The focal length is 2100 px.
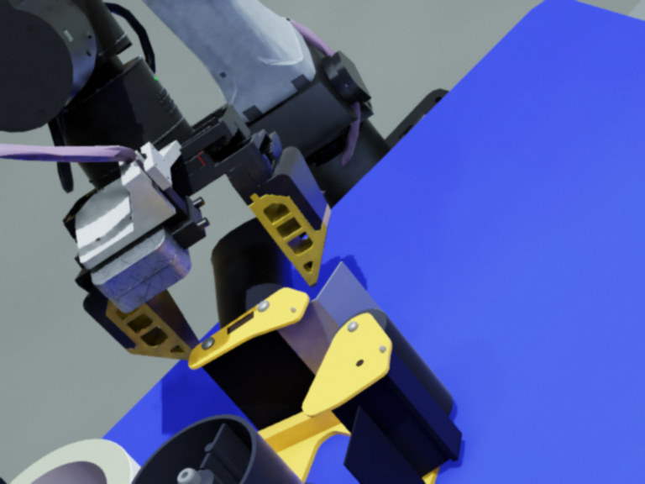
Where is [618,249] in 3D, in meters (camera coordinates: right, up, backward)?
(0.141, -0.003, -1.001)

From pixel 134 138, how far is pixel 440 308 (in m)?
0.174

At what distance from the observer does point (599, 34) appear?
1.146 metres

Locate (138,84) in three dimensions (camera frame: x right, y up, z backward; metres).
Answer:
(-0.090, 0.077, -1.030)

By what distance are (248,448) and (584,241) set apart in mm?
192

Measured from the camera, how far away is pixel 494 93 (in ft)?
3.827

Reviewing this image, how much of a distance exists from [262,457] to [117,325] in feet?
0.489

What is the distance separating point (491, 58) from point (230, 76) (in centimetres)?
24.8

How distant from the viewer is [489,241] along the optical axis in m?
1.068

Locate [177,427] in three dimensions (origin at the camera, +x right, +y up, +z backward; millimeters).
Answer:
(-77, -98, -1112)

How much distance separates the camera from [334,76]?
1432 mm

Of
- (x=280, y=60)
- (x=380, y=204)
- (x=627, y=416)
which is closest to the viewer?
(x=627, y=416)

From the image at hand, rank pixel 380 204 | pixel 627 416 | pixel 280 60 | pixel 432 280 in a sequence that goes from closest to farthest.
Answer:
pixel 627 416 → pixel 432 280 → pixel 380 204 → pixel 280 60

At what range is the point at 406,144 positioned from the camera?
118.2 cm

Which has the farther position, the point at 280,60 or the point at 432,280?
the point at 280,60

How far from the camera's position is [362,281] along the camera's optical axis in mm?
1109

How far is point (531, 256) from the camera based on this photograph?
1.038m

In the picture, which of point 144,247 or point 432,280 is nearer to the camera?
point 144,247

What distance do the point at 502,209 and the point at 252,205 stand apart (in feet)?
0.451

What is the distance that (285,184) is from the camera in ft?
3.361

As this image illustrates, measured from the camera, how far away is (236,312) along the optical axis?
41.75 inches

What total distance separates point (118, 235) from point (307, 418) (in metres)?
0.135

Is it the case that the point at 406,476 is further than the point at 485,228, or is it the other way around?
the point at 485,228
